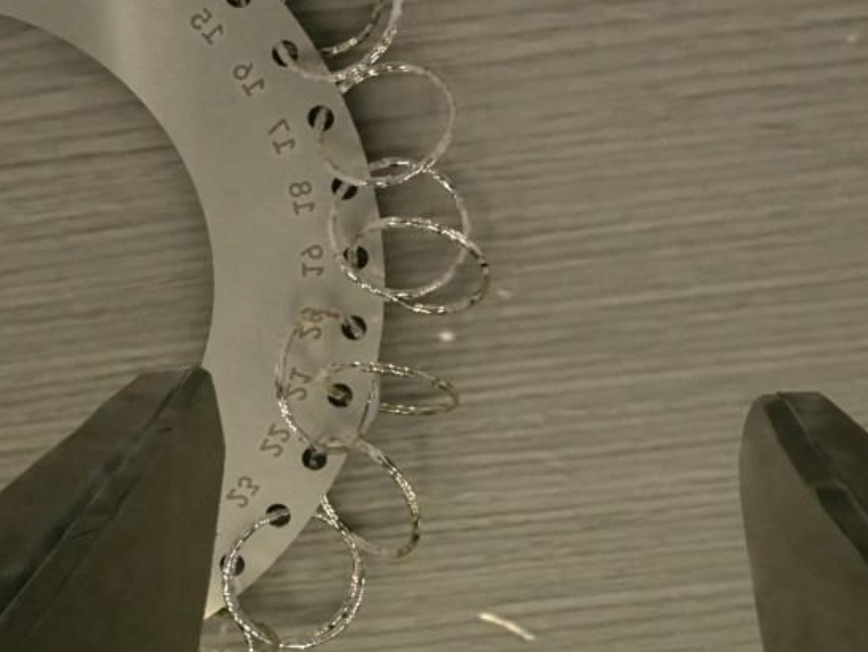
1. How much reach is still needed along the approach axis to get level with the silver keyring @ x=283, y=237?
8.9 centimeters
2. For alignment with the silver keyring, what lateral step should the arm take?
3.5 centimeters to the left
